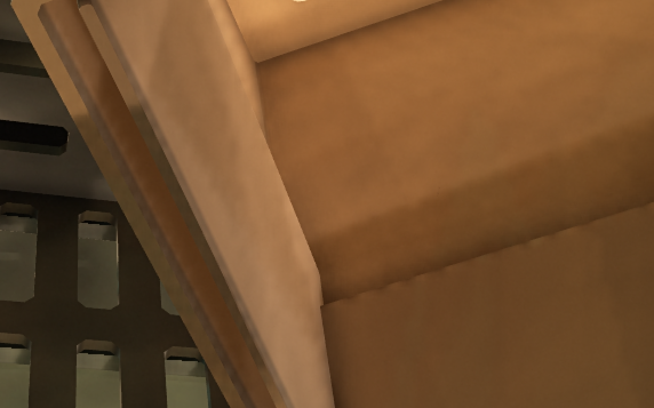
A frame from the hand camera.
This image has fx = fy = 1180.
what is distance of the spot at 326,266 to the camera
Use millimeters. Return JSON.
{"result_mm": 207}

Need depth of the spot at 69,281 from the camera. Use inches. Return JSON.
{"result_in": 9.9}

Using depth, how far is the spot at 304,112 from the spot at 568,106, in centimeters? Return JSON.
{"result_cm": 5.3}

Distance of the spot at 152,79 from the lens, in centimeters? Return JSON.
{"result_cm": 11.9}

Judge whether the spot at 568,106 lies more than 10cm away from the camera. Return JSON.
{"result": true}

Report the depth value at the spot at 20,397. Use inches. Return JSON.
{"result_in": 14.3}

